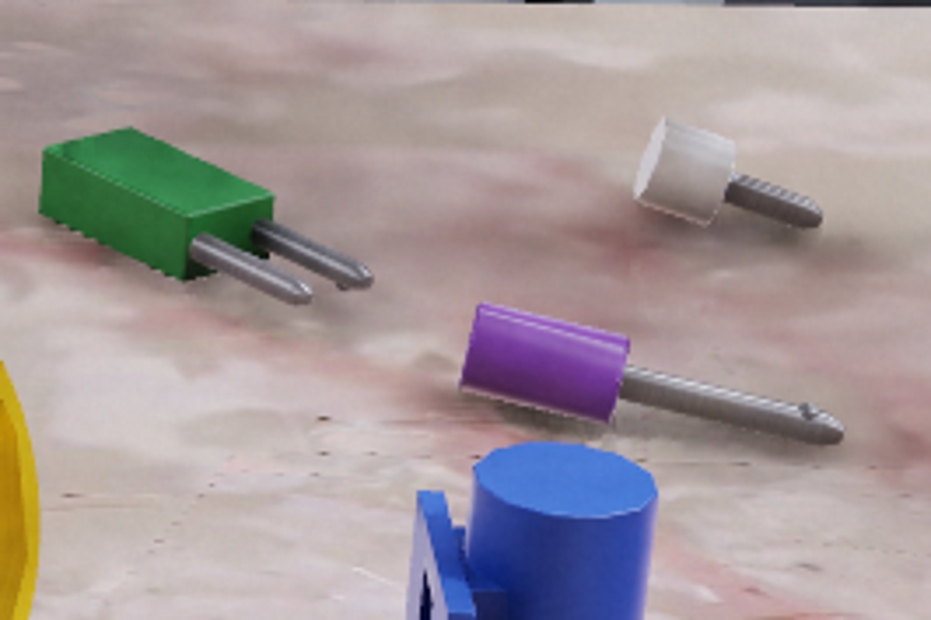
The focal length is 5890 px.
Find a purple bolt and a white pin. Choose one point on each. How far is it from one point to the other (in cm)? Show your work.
Purple bolt: pixel (519, 352), depth ≈ 96.7 cm
White pin: pixel (698, 180), depth ≈ 105.9 cm
Difference across the image ≈ 4.3 cm
Depth difference = 105.9 − 96.7 = 9.2 cm
Straight-line distance = √(difference across the image² + depth difference²) = √(4.3² + 9.2²) = 10.2 cm
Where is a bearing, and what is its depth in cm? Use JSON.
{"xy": [540, 558], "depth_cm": 82.7}
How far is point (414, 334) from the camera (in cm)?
100.3
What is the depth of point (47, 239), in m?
1.021
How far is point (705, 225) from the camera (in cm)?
106.8
